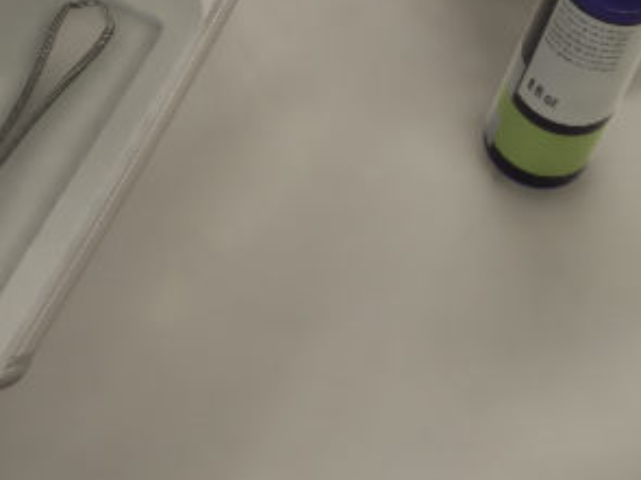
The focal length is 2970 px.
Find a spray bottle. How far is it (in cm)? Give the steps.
Pixel: (537, 122)
Endpoints: (523, 33), (629, 80)
Size in pixels = sqrt((629 - 523)**2 + (80 - 33)**2) = 116 px
Actual size ~ 5.0 cm
Depth = focal length * actual size / size in pixels = 2970 * 5.0 / 116 = 128.0 cm
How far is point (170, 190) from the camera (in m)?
1.285
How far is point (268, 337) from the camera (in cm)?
125.6
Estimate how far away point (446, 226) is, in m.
1.315
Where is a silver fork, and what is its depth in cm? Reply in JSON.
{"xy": [70, 42], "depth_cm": 115.7}
